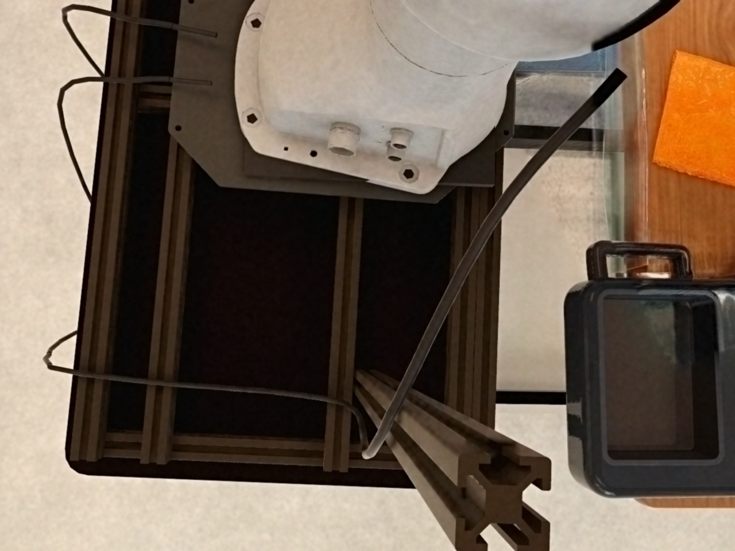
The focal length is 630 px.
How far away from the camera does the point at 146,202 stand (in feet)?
1.848

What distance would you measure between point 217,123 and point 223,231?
0.101m

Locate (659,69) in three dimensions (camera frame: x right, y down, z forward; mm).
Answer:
(263, -185, 569)

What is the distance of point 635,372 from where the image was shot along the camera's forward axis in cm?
52.4

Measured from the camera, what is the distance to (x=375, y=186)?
0.516 metres

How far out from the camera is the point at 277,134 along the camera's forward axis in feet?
1.656

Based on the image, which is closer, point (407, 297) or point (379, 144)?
point (379, 144)

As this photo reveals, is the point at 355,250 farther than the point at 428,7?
Yes

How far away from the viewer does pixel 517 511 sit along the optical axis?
0.132m

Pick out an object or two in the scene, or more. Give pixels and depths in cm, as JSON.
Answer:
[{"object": "black toy stove", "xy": [645, 396], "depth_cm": 52.3}]

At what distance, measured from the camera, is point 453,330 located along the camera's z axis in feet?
1.741

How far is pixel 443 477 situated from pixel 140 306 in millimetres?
440

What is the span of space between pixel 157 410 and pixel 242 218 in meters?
0.180

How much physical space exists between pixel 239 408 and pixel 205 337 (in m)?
0.070

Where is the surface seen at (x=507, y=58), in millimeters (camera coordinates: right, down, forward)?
(45, -69, 202)

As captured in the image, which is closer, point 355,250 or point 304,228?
point 355,250

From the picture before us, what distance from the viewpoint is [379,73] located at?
410 mm

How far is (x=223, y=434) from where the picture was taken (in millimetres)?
546
